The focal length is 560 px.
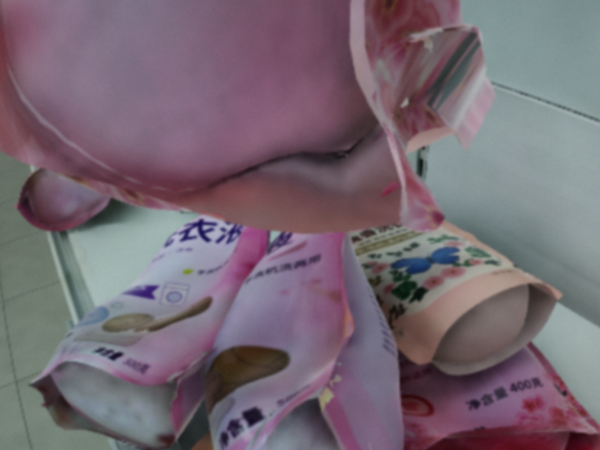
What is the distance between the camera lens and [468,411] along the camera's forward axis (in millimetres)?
258

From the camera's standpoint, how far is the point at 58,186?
45.8 cm

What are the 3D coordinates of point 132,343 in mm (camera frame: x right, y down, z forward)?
(-77, 52, 243)

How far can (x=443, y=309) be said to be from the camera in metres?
0.247

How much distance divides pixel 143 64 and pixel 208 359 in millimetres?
188

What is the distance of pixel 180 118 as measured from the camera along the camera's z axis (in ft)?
0.243

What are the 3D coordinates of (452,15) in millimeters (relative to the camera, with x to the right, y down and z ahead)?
(23, -33, 81)

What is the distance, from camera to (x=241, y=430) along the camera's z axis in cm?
18.6

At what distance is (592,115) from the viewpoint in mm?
298

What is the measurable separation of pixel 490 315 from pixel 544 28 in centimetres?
19.1

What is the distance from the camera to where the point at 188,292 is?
308 millimetres

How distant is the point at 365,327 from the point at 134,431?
0.406 ft

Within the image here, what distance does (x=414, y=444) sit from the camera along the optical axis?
0.215m

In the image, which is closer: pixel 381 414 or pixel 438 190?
pixel 381 414

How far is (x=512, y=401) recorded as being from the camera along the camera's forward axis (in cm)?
25.8

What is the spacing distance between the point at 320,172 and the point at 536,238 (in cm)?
32.6

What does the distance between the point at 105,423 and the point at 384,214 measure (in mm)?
229

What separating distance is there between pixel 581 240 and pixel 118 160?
32.7 centimetres

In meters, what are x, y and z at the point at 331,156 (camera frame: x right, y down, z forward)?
(0.005, -0.011, 0.087)
